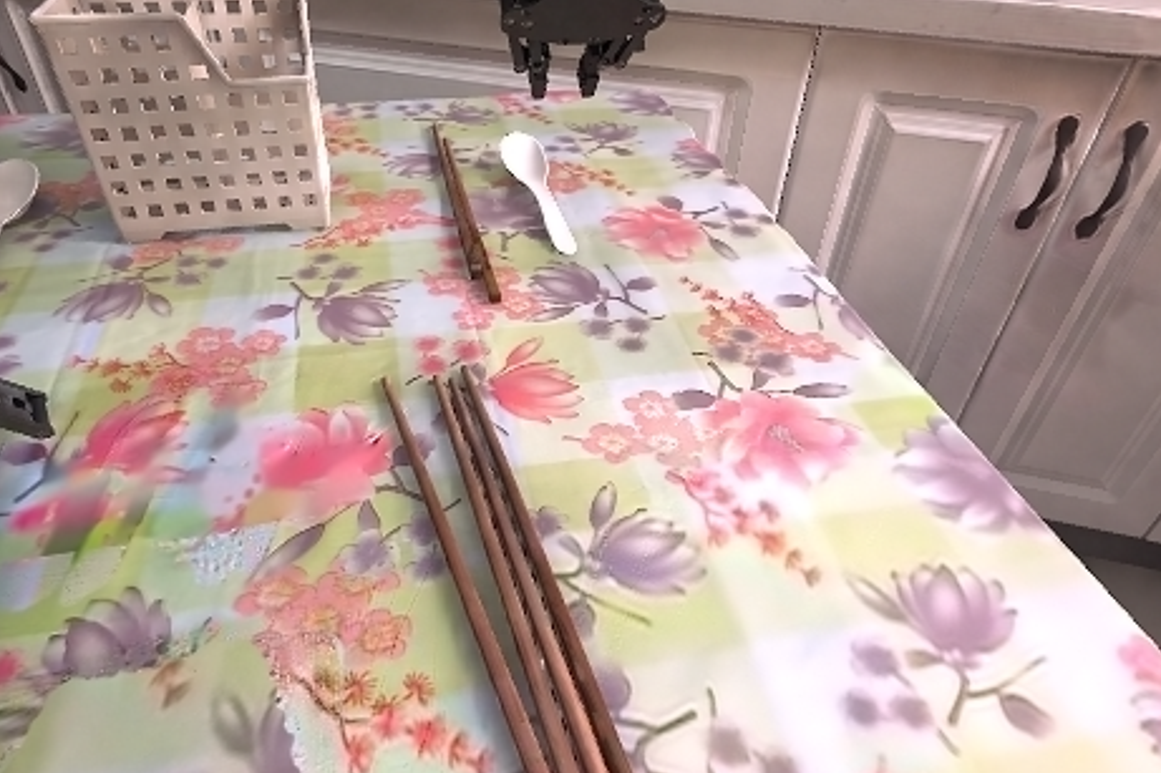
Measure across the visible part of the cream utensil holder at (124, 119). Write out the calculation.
True size ≈ 15.1 cm
Edge pixels: (70, 114), (316, 95)
Size in pixels = √((316 - 70)² + (114 - 95)²) = 247 px
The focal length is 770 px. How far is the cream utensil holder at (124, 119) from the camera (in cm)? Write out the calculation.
Depth = focal length · true size / size in pixels = 770 · 15.1 / 247 = 47.1 cm
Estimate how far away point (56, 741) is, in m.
0.284
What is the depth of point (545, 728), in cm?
28.4
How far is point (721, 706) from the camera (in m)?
0.301
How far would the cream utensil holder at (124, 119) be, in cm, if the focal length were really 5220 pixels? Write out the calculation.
Depth = focal length · true size / size in pixels = 5220 · 15.1 / 247 = 319.1 cm
